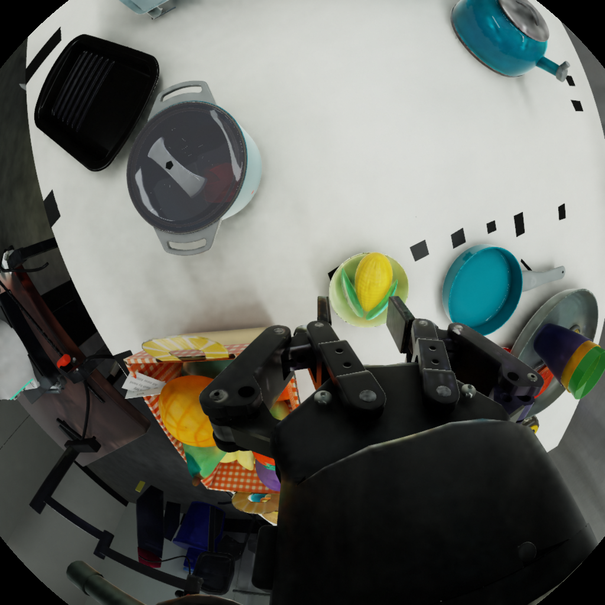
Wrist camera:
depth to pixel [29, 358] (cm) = 30.9
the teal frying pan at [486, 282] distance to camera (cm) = 27.4
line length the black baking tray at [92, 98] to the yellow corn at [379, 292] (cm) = 43.9
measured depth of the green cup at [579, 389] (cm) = 21.0
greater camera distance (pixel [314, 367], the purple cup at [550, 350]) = purple cup at [550, 350]
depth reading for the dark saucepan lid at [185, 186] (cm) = 16.7
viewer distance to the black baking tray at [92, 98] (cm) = 19.5
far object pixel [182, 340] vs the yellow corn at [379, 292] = yellow corn at [379, 292]
